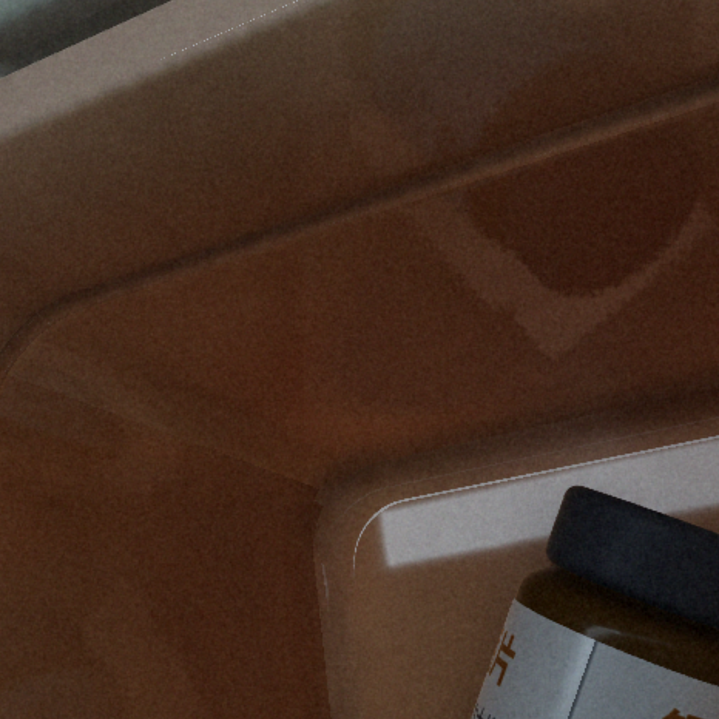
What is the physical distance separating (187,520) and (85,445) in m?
0.039

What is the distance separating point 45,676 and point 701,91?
6.31 inches

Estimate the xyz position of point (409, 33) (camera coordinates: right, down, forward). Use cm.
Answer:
(0.7, -4.4, 16.5)

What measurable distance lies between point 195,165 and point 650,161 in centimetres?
7.2

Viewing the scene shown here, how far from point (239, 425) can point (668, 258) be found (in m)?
0.111

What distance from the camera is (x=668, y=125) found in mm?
184

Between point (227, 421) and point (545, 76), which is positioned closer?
point (545, 76)

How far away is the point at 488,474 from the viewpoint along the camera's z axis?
312 mm

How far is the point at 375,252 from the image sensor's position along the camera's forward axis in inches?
8.47

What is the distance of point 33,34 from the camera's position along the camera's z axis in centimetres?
18.9

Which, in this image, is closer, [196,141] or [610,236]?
[196,141]

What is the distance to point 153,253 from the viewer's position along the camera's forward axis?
216mm

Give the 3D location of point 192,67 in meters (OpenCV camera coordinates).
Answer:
(-0.023, -0.041, 0.168)

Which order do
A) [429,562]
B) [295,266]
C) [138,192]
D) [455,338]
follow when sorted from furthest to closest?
[429,562] > [455,338] > [295,266] > [138,192]

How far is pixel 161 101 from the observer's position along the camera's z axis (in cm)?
17.4

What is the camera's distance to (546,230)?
21.3 centimetres

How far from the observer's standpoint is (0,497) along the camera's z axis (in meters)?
0.235
